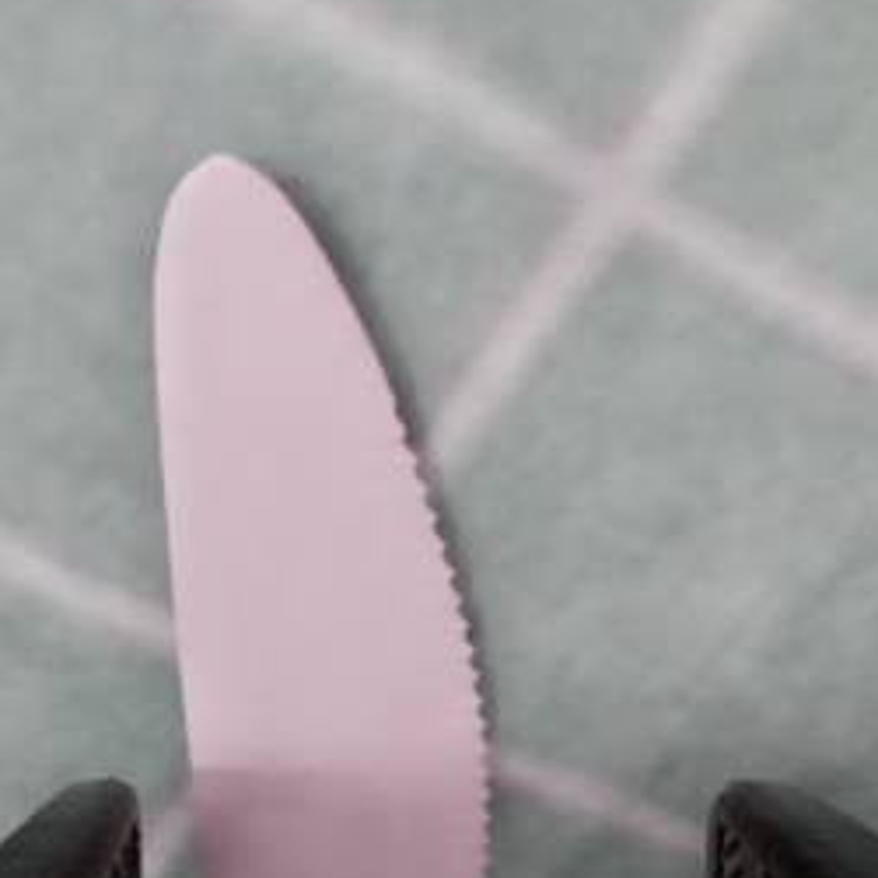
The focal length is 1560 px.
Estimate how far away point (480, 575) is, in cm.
10.4
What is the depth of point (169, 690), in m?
0.109
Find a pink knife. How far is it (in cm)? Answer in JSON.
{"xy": [260, 393], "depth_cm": 9.3}
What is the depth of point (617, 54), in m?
0.086
